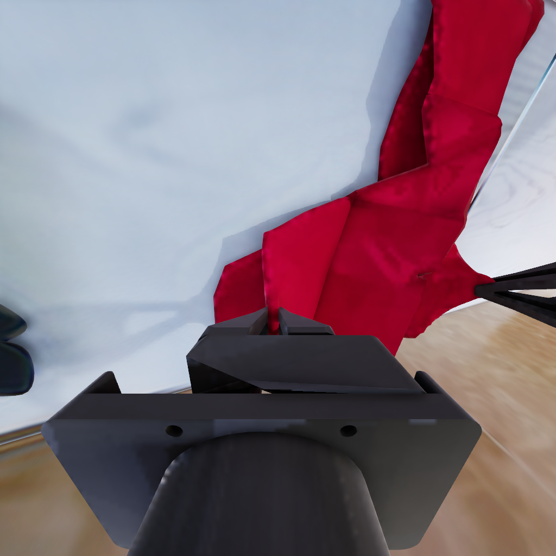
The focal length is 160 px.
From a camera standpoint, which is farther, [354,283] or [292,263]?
[354,283]

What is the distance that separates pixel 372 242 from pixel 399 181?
5.5 cm

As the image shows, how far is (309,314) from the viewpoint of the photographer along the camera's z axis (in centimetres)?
18.8

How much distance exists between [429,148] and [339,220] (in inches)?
3.34

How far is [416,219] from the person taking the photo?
0.481ft

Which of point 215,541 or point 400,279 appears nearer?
point 215,541

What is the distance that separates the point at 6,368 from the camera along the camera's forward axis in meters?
0.129

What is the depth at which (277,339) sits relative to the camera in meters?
0.060

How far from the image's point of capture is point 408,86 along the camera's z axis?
13.4cm

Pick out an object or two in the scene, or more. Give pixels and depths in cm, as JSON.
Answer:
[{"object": "folded red cloth", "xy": [372, 255], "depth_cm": 16.4}]

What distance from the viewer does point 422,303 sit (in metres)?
0.238

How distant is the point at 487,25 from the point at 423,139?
0.200 feet

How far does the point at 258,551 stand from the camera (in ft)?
0.078

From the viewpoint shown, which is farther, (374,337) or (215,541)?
(374,337)

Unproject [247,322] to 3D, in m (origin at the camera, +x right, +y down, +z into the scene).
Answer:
(-0.014, 0.021, 0.075)

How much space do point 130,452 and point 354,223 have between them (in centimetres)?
19.6

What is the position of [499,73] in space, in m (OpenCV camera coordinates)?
(0.167, -0.154, 0.123)

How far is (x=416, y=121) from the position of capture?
0.486ft
